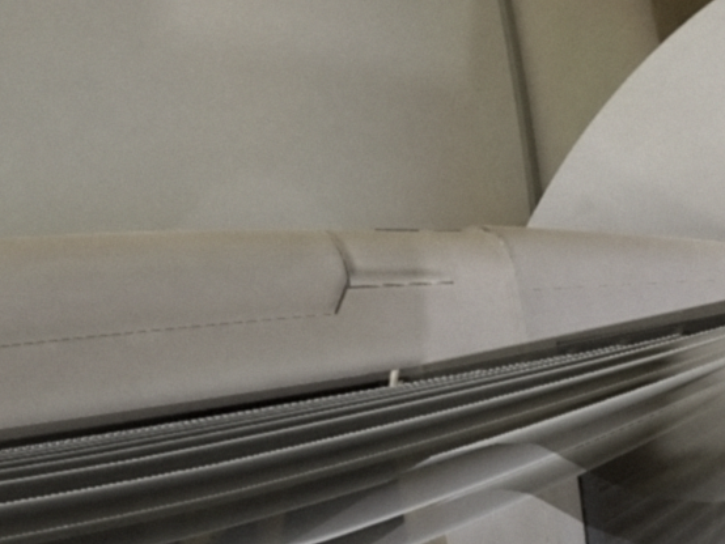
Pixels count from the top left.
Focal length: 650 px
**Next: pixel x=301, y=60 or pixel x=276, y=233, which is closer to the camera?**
pixel x=276, y=233

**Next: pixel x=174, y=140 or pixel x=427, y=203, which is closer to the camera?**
pixel x=174, y=140

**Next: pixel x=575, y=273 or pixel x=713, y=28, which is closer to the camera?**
pixel x=575, y=273

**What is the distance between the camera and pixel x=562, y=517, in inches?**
7.3

